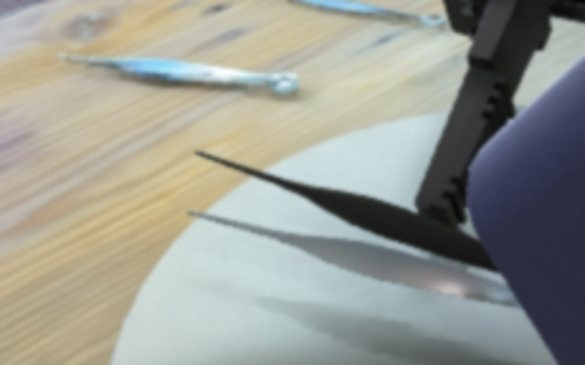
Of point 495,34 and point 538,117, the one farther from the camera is point 495,34.
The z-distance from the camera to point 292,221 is 23.7 cm.
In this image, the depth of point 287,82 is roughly 34.3 cm.
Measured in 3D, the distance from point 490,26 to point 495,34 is 0.3 cm.
